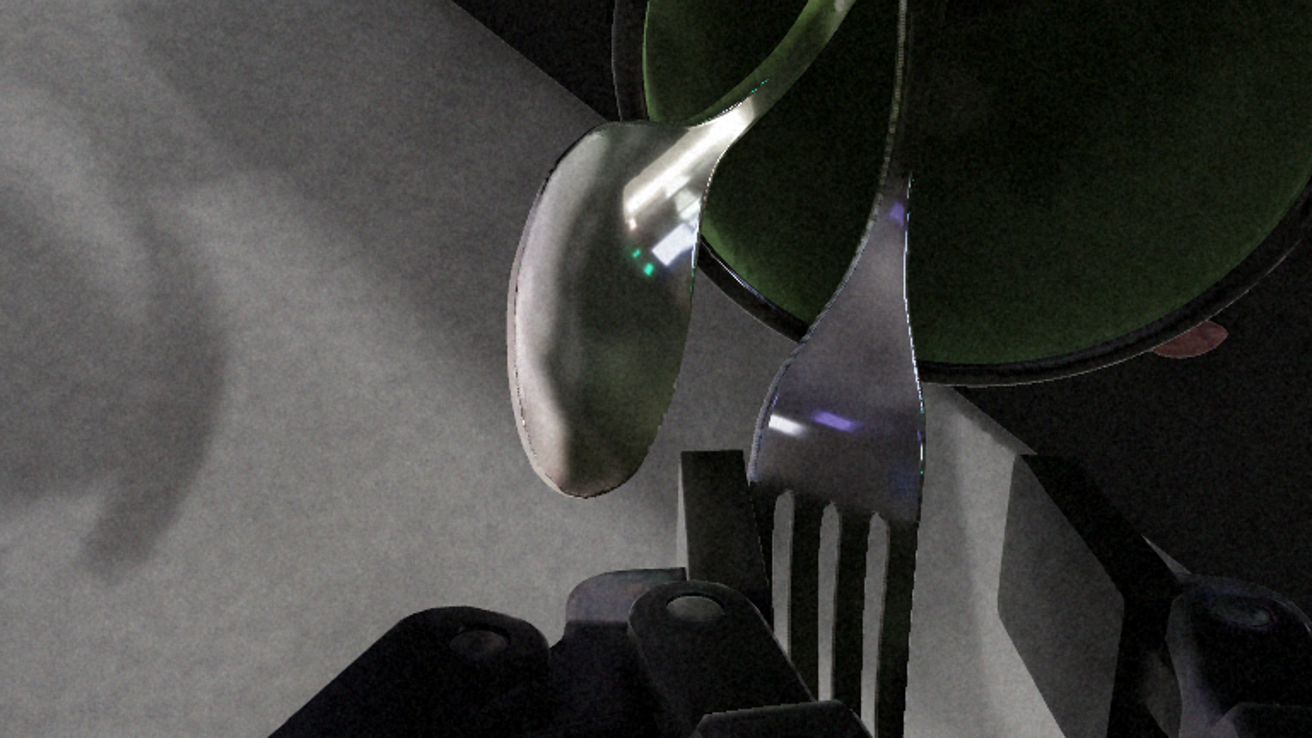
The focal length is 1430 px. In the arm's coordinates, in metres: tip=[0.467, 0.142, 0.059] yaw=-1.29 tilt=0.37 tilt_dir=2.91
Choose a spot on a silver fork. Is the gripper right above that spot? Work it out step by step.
Silver fork: pixel (853, 438)
Going straight down, the gripper lands at: (876, 421)
Offset right in the picture ≈ -0.002 m
Offset up in the picture ≈ -0.001 m
Picture right, in the arm's axes = (cos(yaw), sin(yaw)) = (cos(-1.29), sin(-1.29)) = (0.277, -0.961)
Picture up, in the arm's axes = (-sin(yaw), cos(yaw)) = (0.961, 0.277)
Move = offset right × picture right + offset up × picture up = -0.002 × (0.277, -0.961) + (-0.001) × (0.961, 0.277) = (-0.002, 0.002) m
Goal = tip + move = (0.467, 0.142) + (-0.002, 0.002) = (0.465, 0.144) m
Length of the move = √((-0.002)² + 0.002²) = 0.003 m
Lined up (within 0.02 m)? 0.003 < 0.02, so yes
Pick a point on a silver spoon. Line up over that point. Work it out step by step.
Silver spoon: pixel (627, 310)
Going straight down, the gripper lands at: (876, 421)
Offset right in the picture ≈ -0.032 m
Offset up in the picture ≈ 0.019 m
Picture right, in the arm's axes = (cos(yaw), sin(yaw)) = (cos(-1.29), sin(-1.29)) = (0.277, -0.961)
Picture up, in the arm's axes = (-sin(yaw), cos(yaw)) = (0.961, 0.277)
Move = offset right × picture right + offset up × picture up = -0.032 × (0.277, -0.961) + 0.019 × (0.961, 0.277) = (0.009, 0.036) m
Goal = tip + move = (0.467, 0.142) + (0.009, 0.036) = (0.476, 0.178) m
Length of the move = √(0.009² + 0.036²) = 0.037 m
Lined up before the move (within 0.02 m)? 0.037 ≥ 0.02, so no
